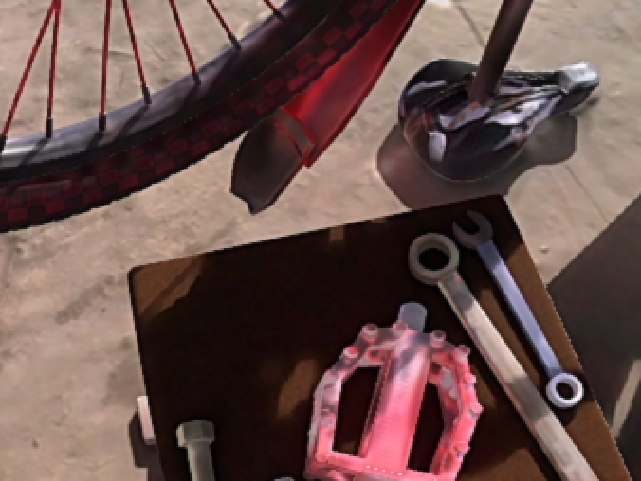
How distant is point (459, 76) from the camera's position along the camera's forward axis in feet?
2.327

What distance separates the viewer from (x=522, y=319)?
0.366 metres

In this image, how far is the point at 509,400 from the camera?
34.7 centimetres

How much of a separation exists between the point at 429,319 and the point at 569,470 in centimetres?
10.5

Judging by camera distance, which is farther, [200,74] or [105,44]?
[200,74]

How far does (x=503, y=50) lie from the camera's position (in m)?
0.632

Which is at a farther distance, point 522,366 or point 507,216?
point 507,216

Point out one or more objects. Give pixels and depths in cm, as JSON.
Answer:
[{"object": "large combination wrench", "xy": [552, 440], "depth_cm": 33.0}, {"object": "red pedal", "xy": [382, 461], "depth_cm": 30.5}]

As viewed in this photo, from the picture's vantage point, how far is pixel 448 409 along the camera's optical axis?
336mm

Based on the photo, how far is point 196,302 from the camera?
1.216 ft

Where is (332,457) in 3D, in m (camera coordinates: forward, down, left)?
(0.304, 0.093, -0.004)

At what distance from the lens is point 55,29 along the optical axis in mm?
371

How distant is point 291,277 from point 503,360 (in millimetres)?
117

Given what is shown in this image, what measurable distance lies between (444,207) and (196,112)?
0.561 feet

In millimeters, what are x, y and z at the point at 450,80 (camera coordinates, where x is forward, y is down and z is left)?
(708, -161, -129)

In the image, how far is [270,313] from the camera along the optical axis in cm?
36.9

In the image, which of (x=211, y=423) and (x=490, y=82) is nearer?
(x=211, y=423)

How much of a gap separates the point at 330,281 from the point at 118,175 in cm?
16.0
